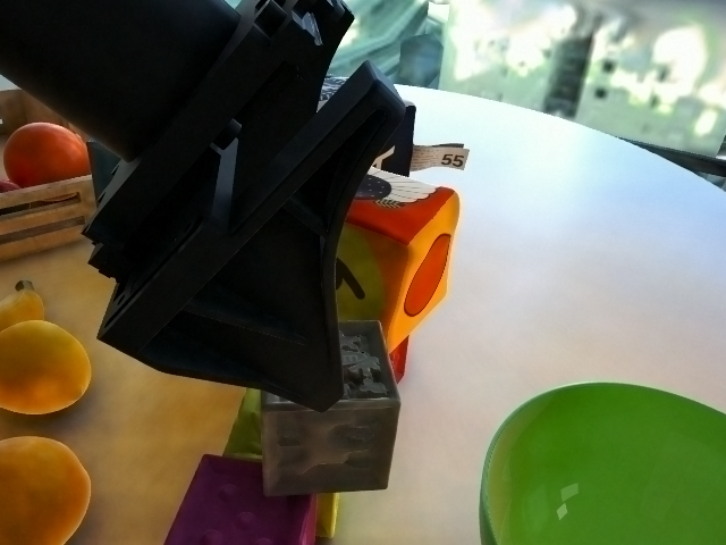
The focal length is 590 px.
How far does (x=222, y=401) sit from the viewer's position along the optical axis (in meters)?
0.376

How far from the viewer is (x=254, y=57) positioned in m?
0.146

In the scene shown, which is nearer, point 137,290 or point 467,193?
point 137,290

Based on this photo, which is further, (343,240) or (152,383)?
(152,383)

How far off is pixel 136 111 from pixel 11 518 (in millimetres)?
192

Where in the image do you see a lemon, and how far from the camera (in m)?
(23,366), 0.325 m

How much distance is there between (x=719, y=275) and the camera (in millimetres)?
553

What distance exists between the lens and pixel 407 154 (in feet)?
1.351

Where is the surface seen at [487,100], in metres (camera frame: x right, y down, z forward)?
(0.203, -0.281, 0.967)

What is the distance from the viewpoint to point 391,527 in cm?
31.1

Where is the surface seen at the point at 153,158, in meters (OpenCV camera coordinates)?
(-0.055, -0.030, 0.157)

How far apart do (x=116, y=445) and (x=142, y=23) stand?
0.266 m

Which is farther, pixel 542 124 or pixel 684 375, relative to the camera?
pixel 542 124

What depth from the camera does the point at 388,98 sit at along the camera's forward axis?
0.131 metres

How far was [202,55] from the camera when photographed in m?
0.158

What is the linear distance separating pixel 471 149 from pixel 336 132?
675 millimetres

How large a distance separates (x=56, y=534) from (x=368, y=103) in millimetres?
244

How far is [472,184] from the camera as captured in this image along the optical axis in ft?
2.245
